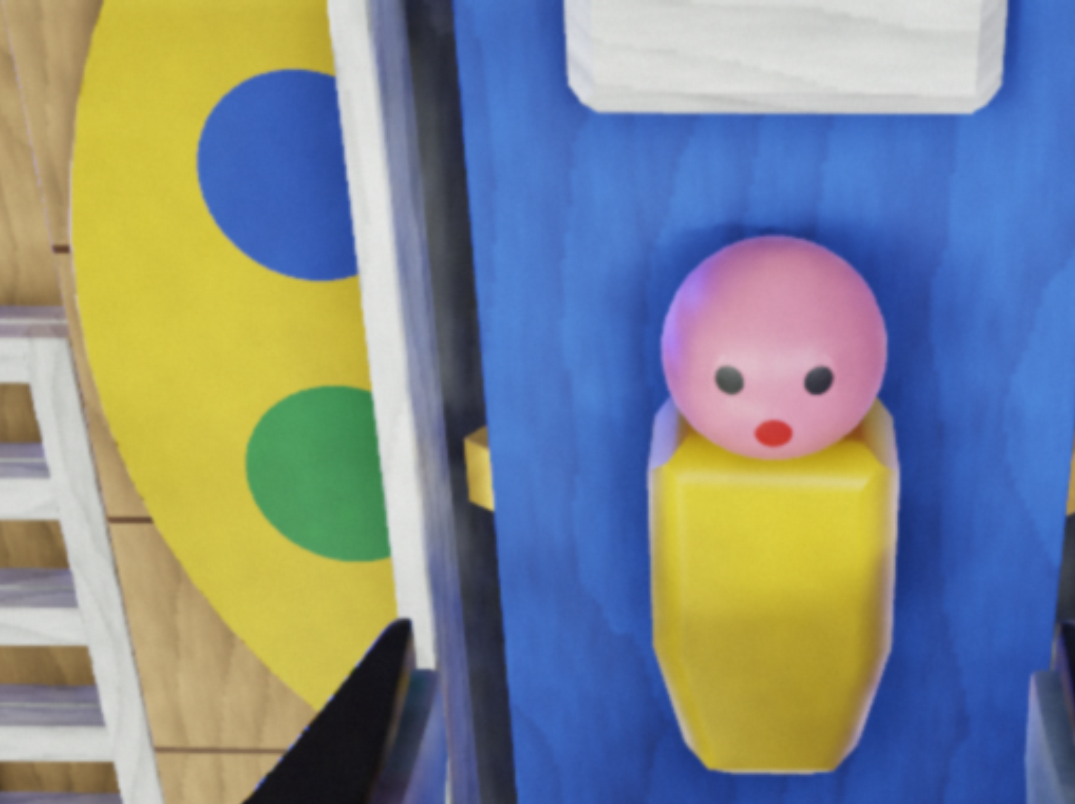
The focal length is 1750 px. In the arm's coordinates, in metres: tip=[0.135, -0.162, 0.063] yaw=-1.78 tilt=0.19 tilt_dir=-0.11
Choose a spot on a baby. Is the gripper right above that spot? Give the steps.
Baby: at (748, 435)
Going straight down, the gripper lands at: (741, 567)
Gap right in the picture ≈ 0.001 m
Gap up in the picture ≈ 0.011 m
Picture right, in the arm's axes = (cos(yaw), sin(yaw)) = (cos(-1.78), sin(-1.78)) = (-0.208, -0.978)
Picture up, in the arm's axes = (-sin(yaw), cos(yaw)) = (0.978, -0.208)
Move = gap right × picture right + gap up × picture up = 0.001 × (-0.208, -0.978) + 0.011 × (0.978, -0.208) = (0.011, -0.003) m
Target = tip + move = (0.135, -0.162) + (0.011, -0.003) = (0.146, -0.165) m
Length of the move = √(0.011² + (-0.003)²) = 0.011 m
Lined up (within 0.02 m)? 0.011 < 0.02, so yes
